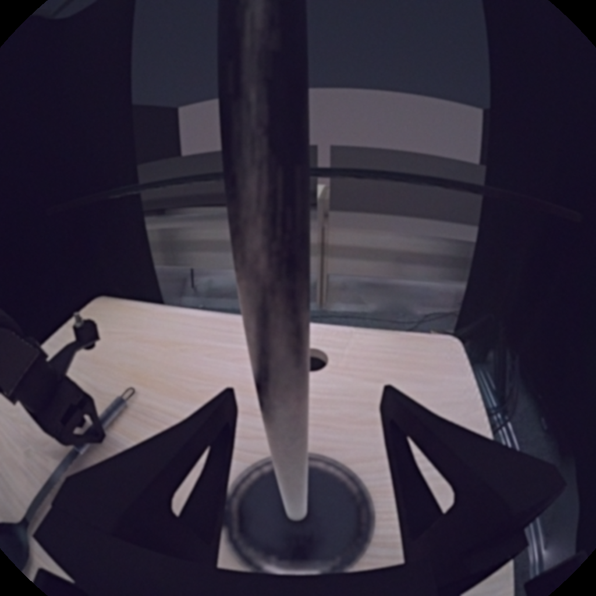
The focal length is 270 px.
Would the hand remain short of the spot at pixel (39, 385) following a 8 centimeters forward move along its axis?
no

In which lateral direction, left or right, does the spot at pixel (39, 385) sit relative to the gripper?
left

How far sideways must you move the gripper to be aligned with the spot at pixel (14, 339) in cm? Leave out the unit. Count right as positive.
-24.3

distance from camera to the spot at pixel (350, 517) in cm? Leave out the unit.
17.9

The spot at pixel (14, 339): how far in front of the fingers, along the direction the hand points in cm? Leave out the unit.
2.7

To line the hand up with the spot at pixel (350, 517), how far left or right, and how far up or down in cm? Leave out the unit. Positive means right and down.
+4.2, +17.0

Up-down offset from the TCP line to the spot at pixel (39, 385), per the wrist camera in cm? Leave out the unit. Use signs: + is down.
+6.0

